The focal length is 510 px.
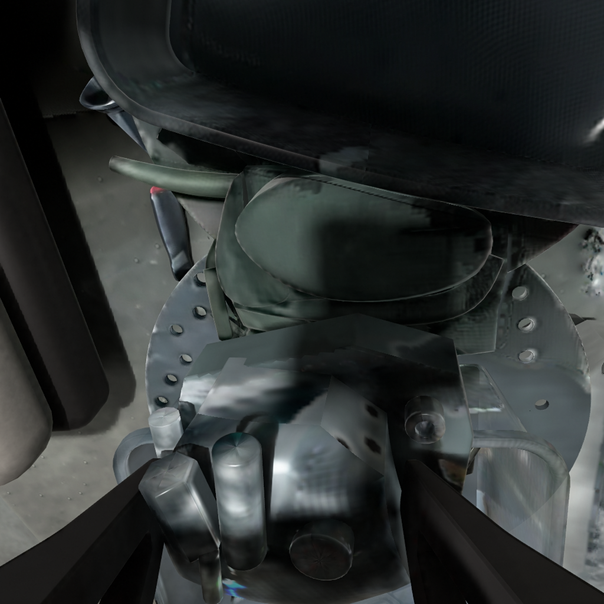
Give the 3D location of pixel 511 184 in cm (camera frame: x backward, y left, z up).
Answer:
(-15.1, -6.2, 3.5)

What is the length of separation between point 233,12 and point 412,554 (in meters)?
0.160

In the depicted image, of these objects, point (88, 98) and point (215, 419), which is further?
point (88, 98)

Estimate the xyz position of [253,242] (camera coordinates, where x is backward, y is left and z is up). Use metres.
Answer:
(-0.167, 0.016, 0.020)

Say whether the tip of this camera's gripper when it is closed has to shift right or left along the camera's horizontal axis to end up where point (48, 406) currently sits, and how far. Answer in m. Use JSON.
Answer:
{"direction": "left", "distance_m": 0.208}

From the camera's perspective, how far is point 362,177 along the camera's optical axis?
0.143 metres

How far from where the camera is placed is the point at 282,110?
164 millimetres

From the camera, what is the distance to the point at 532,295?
0.707 feet

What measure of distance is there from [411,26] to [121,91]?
0.292ft

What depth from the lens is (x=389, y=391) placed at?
11.2cm

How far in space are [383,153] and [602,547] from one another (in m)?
0.312

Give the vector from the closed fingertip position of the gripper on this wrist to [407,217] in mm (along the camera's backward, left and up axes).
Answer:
(-50, -37, 66)

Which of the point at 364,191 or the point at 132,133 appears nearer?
the point at 364,191

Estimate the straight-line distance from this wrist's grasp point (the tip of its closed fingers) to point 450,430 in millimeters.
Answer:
38

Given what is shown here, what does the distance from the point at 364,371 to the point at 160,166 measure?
0.127 meters

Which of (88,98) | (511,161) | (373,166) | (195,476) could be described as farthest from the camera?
(88,98)

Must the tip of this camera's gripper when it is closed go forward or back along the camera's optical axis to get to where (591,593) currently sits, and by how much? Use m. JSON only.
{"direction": "back", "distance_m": 0.050}

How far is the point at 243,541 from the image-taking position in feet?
0.277

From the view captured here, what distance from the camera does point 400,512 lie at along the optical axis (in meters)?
0.116

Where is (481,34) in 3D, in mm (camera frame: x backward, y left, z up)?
(-154, -55, 82)

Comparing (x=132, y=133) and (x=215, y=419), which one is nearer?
(x=215, y=419)

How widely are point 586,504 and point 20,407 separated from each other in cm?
40.1

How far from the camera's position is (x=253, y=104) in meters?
0.162

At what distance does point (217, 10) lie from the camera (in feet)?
0.526

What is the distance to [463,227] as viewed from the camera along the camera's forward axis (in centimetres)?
17.1

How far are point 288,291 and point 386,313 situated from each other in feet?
0.116

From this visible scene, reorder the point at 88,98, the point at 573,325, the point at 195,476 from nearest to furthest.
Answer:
the point at 195,476 → the point at 573,325 → the point at 88,98
